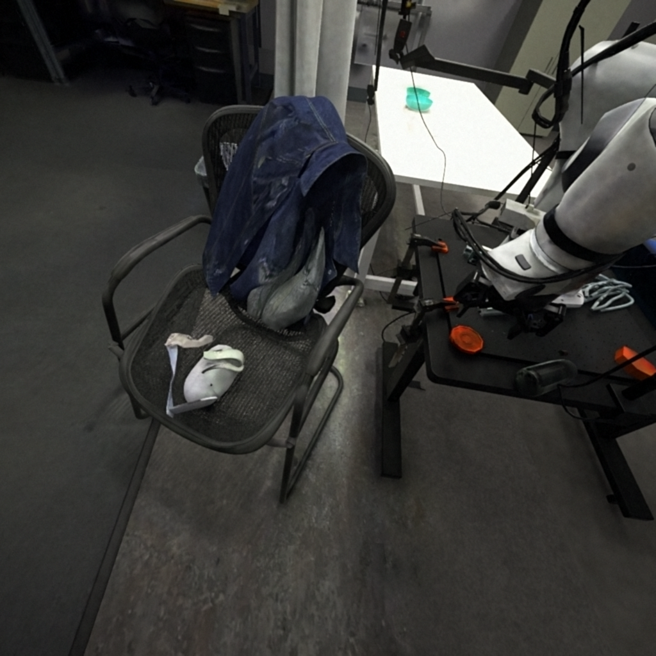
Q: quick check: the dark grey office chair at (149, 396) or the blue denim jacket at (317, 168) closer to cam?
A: The blue denim jacket
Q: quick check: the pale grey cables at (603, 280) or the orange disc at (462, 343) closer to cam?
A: The orange disc
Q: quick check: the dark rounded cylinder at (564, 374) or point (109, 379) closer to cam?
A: The dark rounded cylinder at (564, 374)
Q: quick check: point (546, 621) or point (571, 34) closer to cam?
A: Point (571, 34)
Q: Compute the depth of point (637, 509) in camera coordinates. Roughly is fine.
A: 1.08 m
